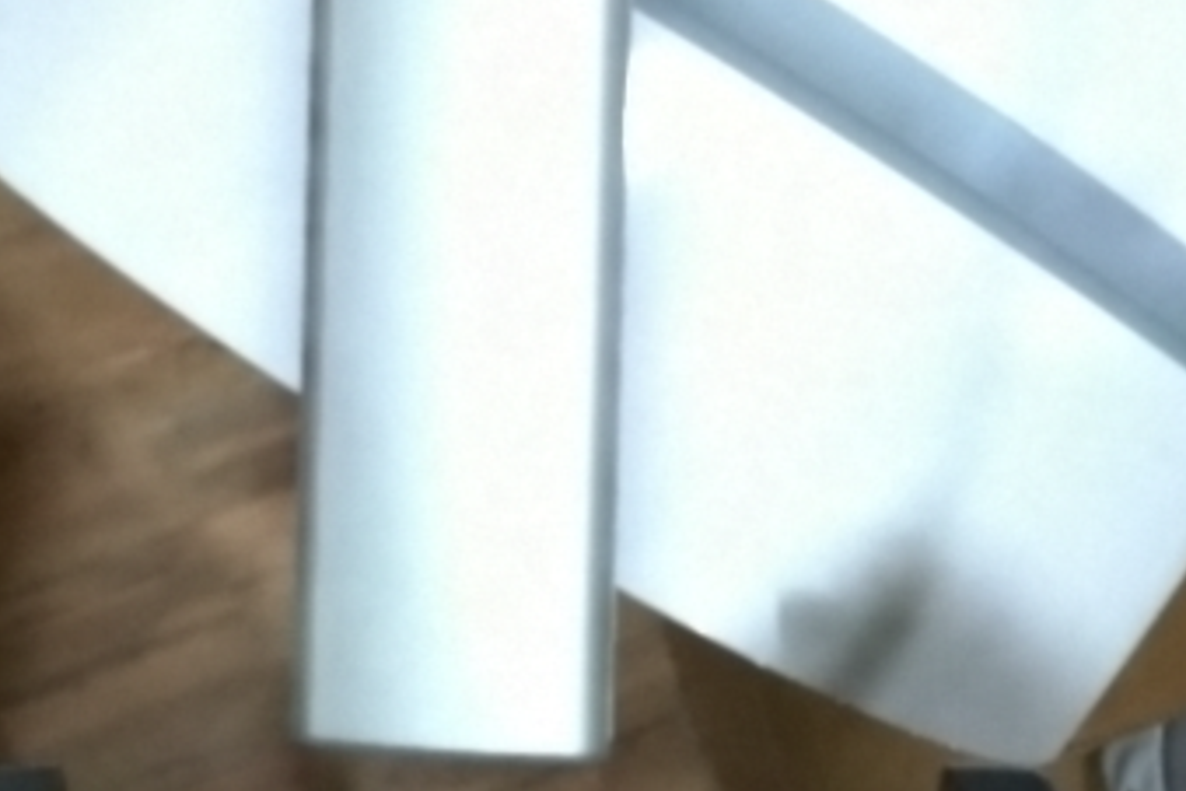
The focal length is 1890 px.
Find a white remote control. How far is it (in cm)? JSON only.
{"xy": [453, 148], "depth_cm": 18.0}
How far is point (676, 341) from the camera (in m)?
0.19
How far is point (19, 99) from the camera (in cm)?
20.9
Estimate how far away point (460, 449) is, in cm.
18.0
